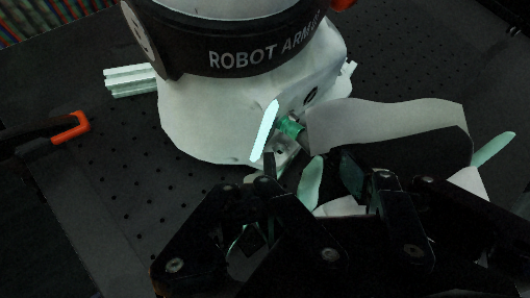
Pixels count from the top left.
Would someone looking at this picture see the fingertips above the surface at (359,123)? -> No.
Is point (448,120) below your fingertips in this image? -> No.
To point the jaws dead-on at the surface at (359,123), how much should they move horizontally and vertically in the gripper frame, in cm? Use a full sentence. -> Depth aside, aligning with the surface at (359,123) needs a move of 5.4 cm to the right and 1.4 cm up.
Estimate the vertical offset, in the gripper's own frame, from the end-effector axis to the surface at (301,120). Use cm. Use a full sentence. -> The gripper-frame vertical offset from the gripper line to the surface at (301,120) comes out to 0.3 cm up.
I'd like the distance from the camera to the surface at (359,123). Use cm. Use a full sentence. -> In this image, the depth of the surface at (359,123) is roughly 20.9 cm.
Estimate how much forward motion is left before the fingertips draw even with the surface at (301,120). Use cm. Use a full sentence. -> The forward distance from the fingertips along the gripper's pointing direction to the surface at (301,120) is 9.8 cm.
